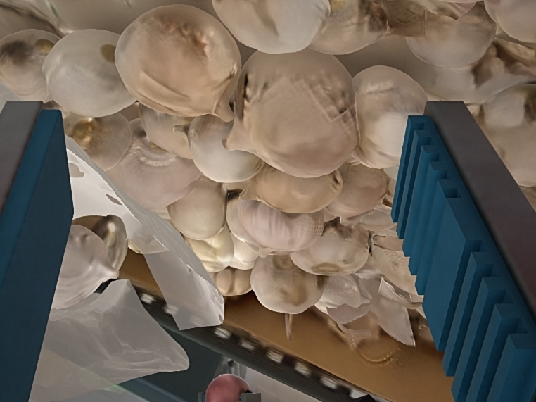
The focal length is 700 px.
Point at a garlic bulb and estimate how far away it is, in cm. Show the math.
Location: (207, 60)
Endpoints: (114, 51), (241, 67)
Size in the image = √((241 - 114)² + (67 - 51)²) = 128 px
True size ≈ 6.5 cm
Distance = focal length × true size / size in the image = 700 × 6.5 / 128 = 35.5 cm
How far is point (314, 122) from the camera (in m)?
0.324
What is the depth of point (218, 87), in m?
0.344
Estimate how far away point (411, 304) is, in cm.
51.7
